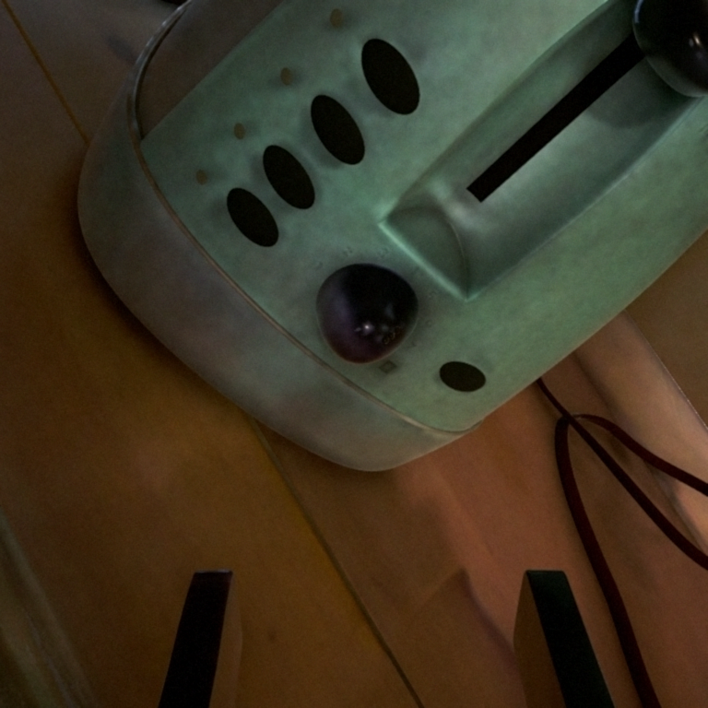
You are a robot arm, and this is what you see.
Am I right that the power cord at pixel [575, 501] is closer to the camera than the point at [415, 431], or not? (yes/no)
No.

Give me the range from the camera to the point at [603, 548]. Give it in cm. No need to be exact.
33 cm.

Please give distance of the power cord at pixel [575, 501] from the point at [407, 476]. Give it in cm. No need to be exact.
12 cm.

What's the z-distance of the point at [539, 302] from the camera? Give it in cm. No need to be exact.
16 cm.

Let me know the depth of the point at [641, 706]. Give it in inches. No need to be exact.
11 in.

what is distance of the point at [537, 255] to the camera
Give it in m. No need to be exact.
0.16 m.

